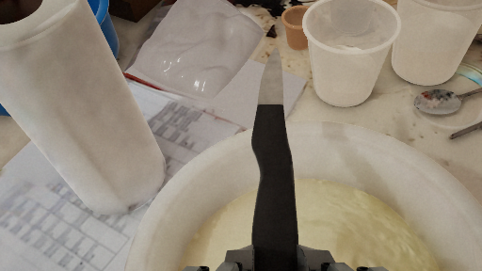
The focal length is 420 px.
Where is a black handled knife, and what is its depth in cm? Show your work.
Location: (271, 136)
Edge pixels: (256, 159), (292, 159)
Span in pixels = 292 − 256 = 36 px
True span ≈ 2.2 cm
Distance from the camera = focal length × true span / span in pixels = 420 × 2.2 / 36 = 25.7 cm
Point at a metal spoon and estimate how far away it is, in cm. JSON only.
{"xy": [443, 101], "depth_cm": 52.9}
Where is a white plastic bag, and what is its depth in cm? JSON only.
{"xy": [189, 55], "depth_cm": 57.1}
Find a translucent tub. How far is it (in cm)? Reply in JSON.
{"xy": [355, 39], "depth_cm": 55.1}
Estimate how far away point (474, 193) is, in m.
0.45
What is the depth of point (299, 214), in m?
0.35
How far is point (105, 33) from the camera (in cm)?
59.8
